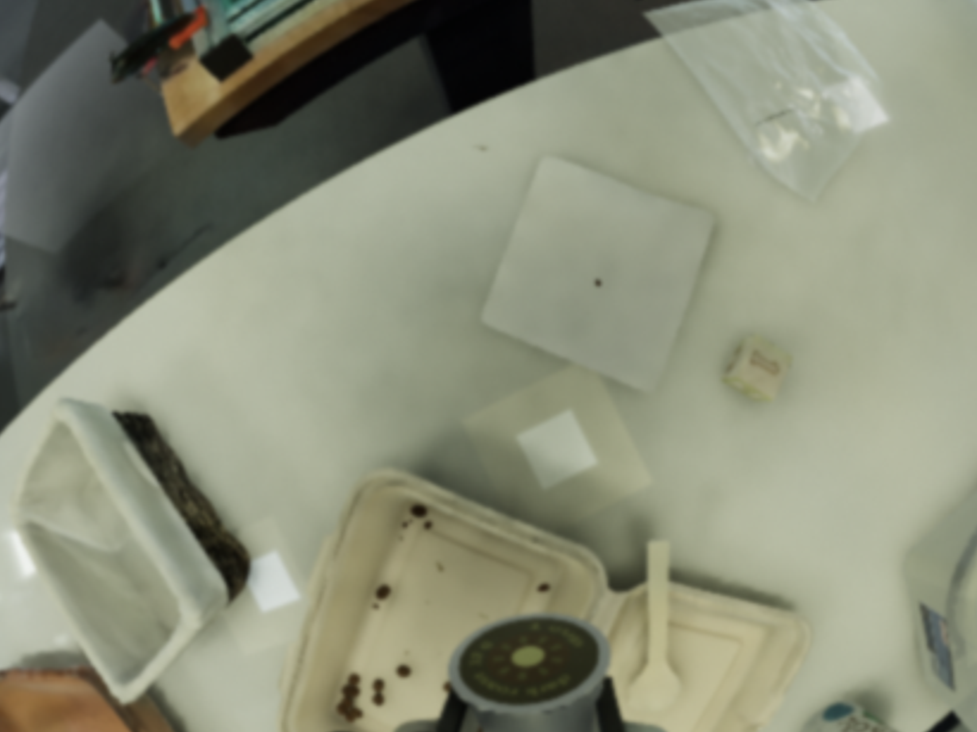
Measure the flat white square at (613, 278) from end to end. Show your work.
Real size ≈ 12.1 cm
Edge pixels: (510, 239), (685, 305)
Size in pixels = √((685 − 510)² + (305 − 239)²) = 187 px
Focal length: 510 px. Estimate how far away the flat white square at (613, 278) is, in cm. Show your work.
Distance from the camera = focal length × real size ÷ size in pixels = 510 × 12.1 ÷ 187 = 33.0 cm
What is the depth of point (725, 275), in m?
0.319
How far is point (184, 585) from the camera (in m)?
0.214
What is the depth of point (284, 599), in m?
0.294
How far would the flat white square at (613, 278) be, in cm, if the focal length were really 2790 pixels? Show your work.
Distance from the camera = focal length × real size ÷ size in pixels = 2790 × 12.1 ÷ 187 = 180.5 cm
